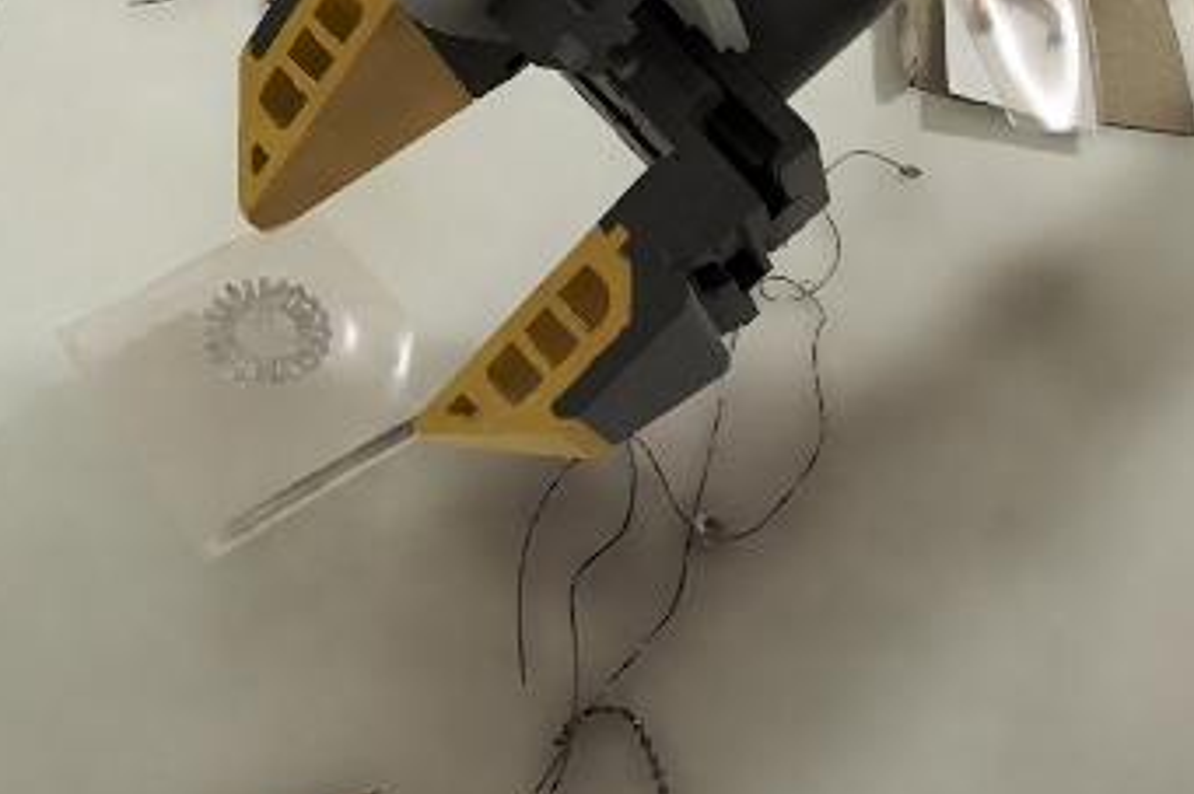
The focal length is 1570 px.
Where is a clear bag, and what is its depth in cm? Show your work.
Pixel: (257, 341)
Edges: (129, 448), (389, 294)
Size in pixels = sqrt((389 - 129)^2 + (448 - 294)^2) = 302 px
True size: about 6.7 cm
Depth = focal length * true size / size in pixels = 1570 * 6.7 / 302 = 34.8 cm
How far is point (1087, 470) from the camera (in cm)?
42.6
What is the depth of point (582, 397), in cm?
31.1
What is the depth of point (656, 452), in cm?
40.5
